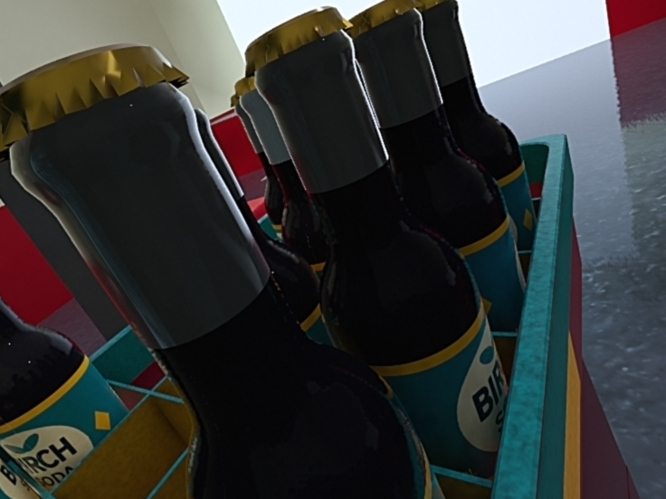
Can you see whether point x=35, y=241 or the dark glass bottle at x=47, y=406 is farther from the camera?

point x=35, y=241

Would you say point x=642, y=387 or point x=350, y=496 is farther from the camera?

point x=642, y=387

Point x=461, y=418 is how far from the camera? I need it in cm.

about 12.3 centimeters

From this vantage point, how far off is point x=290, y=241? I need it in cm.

about 19.9 centimeters

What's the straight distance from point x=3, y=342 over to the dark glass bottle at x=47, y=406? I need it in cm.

about 3.7 centimeters

